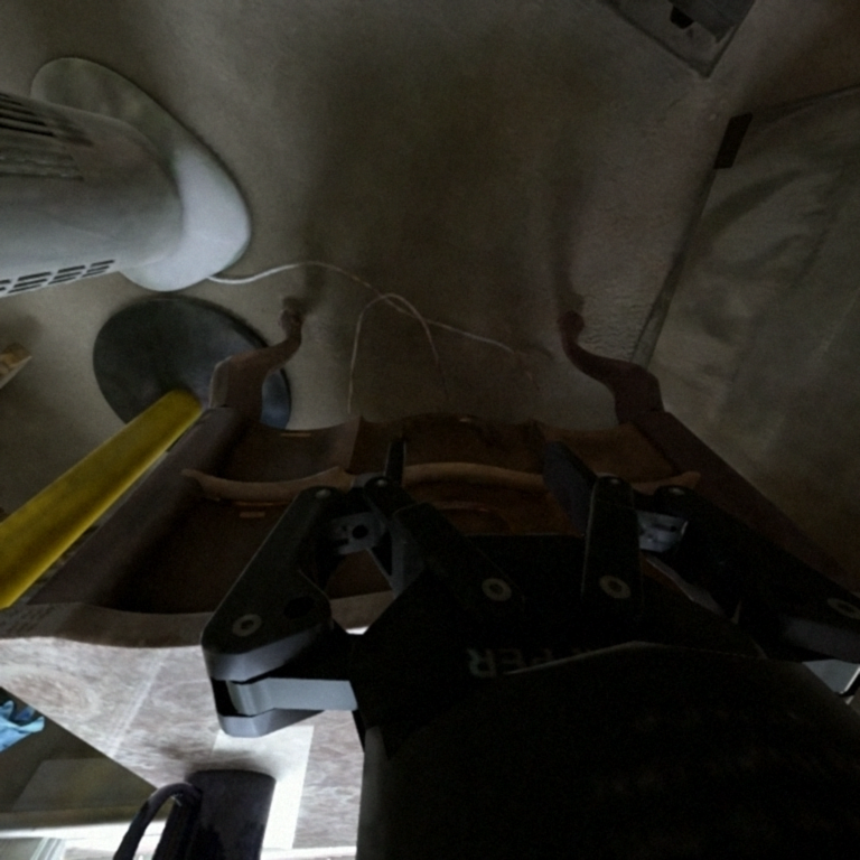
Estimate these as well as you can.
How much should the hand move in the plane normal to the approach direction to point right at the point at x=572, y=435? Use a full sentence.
It's 146 mm right and 74 mm down in the gripper's frame.

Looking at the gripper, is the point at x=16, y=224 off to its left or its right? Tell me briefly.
Going by the photo, left.

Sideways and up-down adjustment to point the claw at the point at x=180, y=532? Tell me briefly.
200 mm left and 89 mm down, then it's aligned.

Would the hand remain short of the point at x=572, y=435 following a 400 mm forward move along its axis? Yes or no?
no

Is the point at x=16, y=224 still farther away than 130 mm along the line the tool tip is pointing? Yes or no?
yes

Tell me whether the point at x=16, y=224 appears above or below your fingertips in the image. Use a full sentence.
In the image, the point at x=16, y=224 is above the fingertips.

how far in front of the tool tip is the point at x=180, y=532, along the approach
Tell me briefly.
Close to 64 mm.

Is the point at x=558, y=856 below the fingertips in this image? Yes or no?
Yes.

